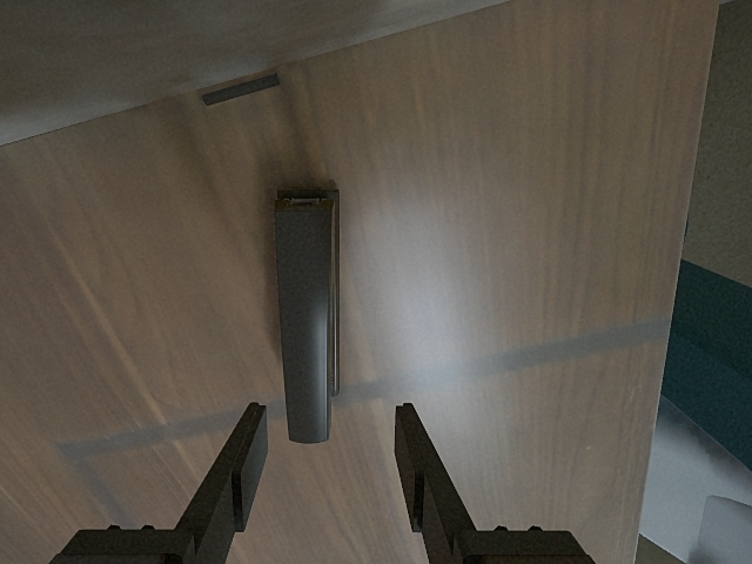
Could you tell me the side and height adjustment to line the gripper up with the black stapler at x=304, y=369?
The offset is 1.6 cm to the left and 0.2 cm up.

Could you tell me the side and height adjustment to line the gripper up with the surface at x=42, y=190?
The offset is 17.5 cm to the left and 10.3 cm up.

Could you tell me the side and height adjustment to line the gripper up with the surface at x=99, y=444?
The offset is 19.8 cm to the left and 10.1 cm down.

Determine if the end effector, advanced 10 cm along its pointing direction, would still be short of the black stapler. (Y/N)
N

